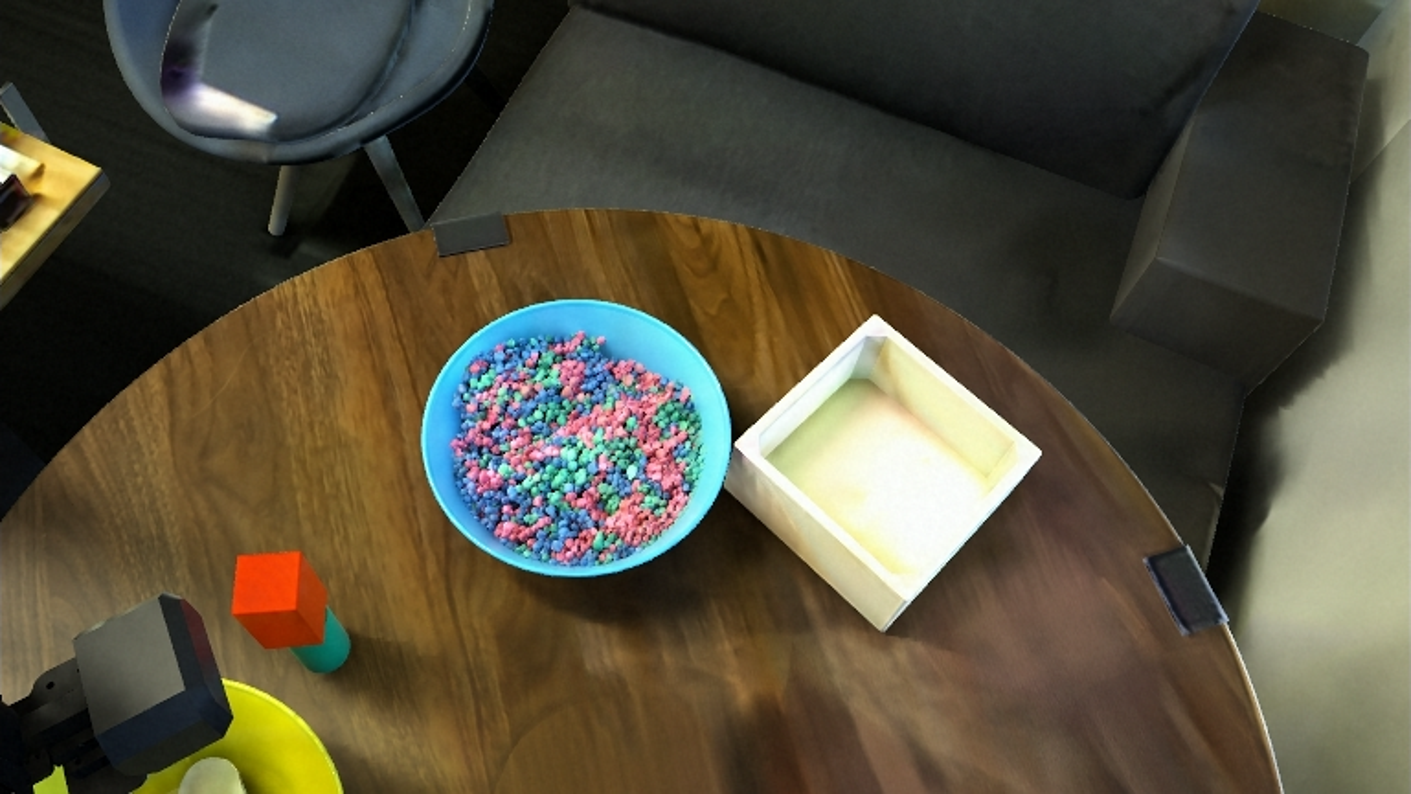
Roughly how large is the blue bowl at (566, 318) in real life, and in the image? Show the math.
Real size: about 17.5 cm
Opposite edges: (422, 438), (730, 438)
Size in the image = 730 - 422 = 308 px
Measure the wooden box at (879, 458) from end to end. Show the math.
Real size: about 14.2 cm
Opposite edges: (795, 552), (953, 378)
Size in the image = sqrt((953 - 795)^2 + (552 - 378)^2) = 235 px
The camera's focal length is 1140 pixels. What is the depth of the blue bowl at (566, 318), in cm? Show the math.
Depth = focal length * real size / size in the image = 1140 * 17.5 / 308 = 64.8 cm
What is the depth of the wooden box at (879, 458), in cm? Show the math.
Depth = focal length * real size / size in the image = 1140 * 14.2 / 235 = 68.9 cm
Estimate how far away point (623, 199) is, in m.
1.595
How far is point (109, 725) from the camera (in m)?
0.410
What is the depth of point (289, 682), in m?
0.631
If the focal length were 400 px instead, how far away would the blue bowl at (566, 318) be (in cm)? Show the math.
Depth = focal length * real size / size in the image = 400 * 17.5 / 308 = 22.7 cm
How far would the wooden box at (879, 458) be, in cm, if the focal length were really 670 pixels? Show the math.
Depth = focal length * real size / size in the image = 670 * 14.2 / 235 = 40.5 cm
